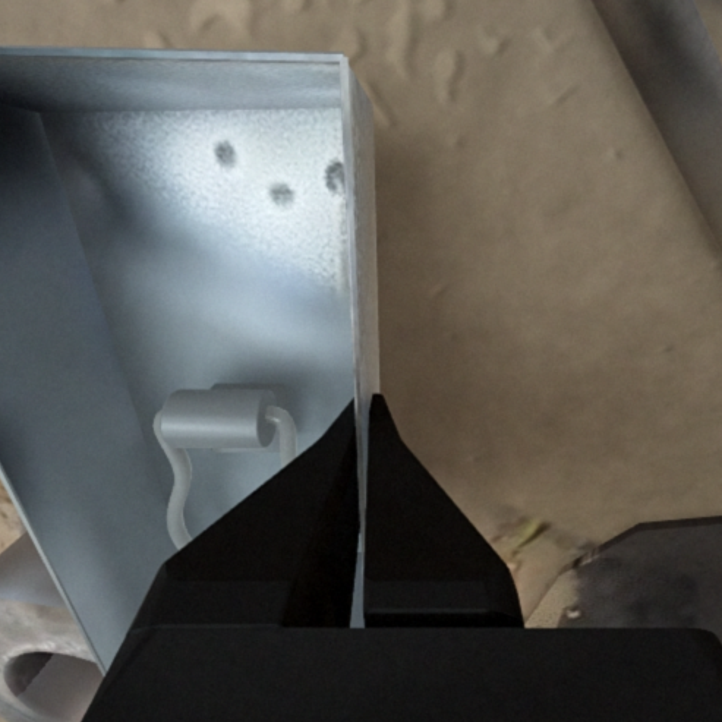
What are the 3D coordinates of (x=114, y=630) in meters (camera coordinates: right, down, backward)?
(-0.089, 0.099, -0.153)

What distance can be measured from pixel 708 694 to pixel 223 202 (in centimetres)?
14.4

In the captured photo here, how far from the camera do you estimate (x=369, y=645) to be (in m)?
0.04

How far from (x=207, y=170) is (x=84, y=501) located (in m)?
0.12

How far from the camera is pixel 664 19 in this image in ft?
0.32

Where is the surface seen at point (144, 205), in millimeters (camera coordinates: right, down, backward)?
(-68, -50, -126)

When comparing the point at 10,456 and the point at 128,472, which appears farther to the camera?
the point at 128,472

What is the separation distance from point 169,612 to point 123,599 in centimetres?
14.2

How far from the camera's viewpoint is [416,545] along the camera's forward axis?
5.4 centimetres

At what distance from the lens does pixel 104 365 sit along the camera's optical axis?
0.14 meters

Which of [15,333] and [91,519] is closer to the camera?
[15,333]

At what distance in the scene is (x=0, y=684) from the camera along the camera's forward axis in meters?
0.24

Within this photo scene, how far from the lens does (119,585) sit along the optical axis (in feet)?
0.51

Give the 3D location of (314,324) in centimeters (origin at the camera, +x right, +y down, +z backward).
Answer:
(-1.6, -1.4, -13.8)

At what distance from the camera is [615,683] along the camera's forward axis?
3.9 centimetres

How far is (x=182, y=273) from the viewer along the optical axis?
13.5cm

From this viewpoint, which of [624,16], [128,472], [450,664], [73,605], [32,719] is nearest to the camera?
[450,664]

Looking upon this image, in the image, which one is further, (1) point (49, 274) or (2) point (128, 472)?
(2) point (128, 472)

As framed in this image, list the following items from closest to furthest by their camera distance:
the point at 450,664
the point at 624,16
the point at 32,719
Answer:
the point at 450,664 → the point at 624,16 → the point at 32,719

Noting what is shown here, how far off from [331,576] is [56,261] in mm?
123

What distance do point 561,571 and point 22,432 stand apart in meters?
0.26

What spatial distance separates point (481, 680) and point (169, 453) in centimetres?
12.1

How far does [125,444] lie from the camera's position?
0.16 metres
